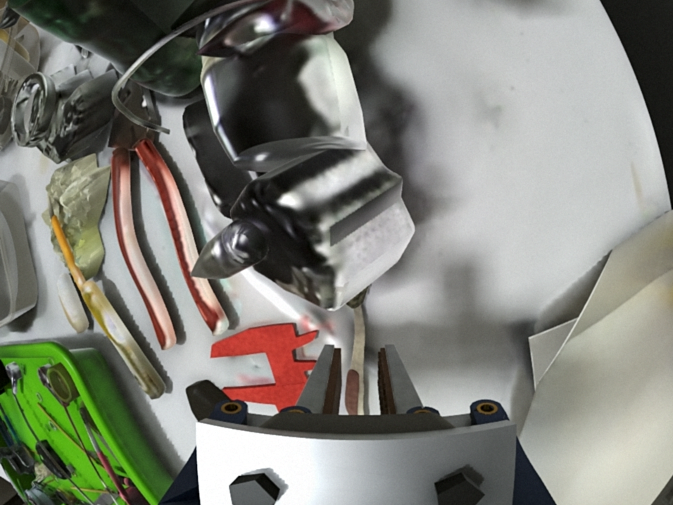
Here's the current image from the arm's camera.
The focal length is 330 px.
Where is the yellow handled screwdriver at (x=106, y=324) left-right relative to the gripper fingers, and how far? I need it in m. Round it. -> left by 0.16 meters
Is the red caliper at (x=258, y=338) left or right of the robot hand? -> left
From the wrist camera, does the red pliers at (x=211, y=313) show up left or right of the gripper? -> left
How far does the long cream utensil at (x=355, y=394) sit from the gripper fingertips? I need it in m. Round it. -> about 0.05 meters
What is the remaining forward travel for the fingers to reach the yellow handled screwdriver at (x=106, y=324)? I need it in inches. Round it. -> about 1 inch
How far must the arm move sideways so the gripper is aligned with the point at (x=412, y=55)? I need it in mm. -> right by 32 millimeters
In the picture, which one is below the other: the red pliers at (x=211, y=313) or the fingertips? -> the fingertips
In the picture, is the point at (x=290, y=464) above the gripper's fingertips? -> no
